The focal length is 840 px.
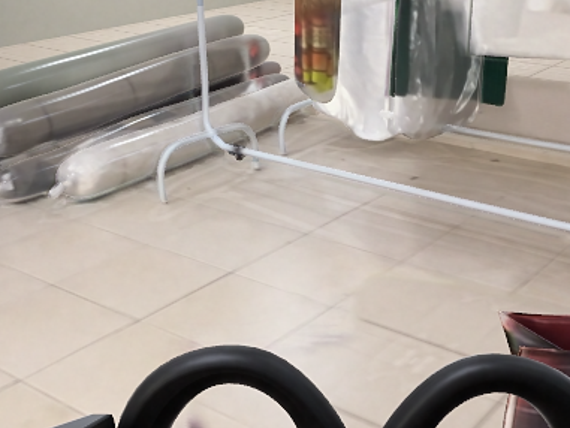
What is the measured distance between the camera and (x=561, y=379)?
0.336 feet

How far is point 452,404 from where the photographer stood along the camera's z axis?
0.103 metres

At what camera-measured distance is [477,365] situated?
0.103 metres

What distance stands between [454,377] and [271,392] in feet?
0.074

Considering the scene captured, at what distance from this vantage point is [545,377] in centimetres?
10.2

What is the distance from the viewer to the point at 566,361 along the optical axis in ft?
1.338

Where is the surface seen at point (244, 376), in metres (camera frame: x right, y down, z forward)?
(-0.005, 0.020, 0.103)

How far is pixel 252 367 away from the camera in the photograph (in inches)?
4.06

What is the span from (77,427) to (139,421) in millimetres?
12

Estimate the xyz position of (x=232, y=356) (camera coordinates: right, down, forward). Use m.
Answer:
(-0.006, 0.018, 0.104)

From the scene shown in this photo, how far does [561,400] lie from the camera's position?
102 millimetres

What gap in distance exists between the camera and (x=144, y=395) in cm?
10.4

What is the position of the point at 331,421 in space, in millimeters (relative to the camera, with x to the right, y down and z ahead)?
(6, 26, 104)

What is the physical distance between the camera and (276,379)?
0.338 feet
